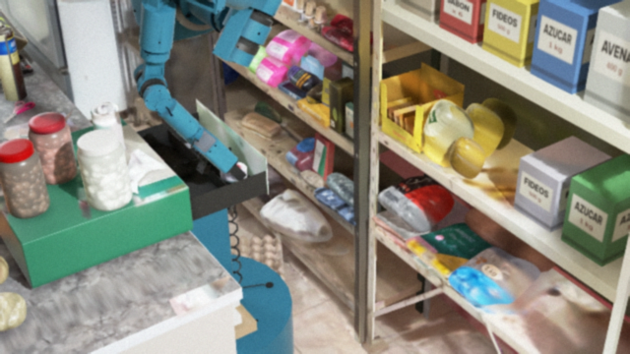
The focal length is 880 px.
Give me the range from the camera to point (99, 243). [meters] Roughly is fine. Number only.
1.8
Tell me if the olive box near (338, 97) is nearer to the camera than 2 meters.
no
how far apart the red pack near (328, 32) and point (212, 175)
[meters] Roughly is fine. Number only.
0.8
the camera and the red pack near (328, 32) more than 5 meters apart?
no
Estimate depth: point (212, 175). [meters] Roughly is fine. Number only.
2.1
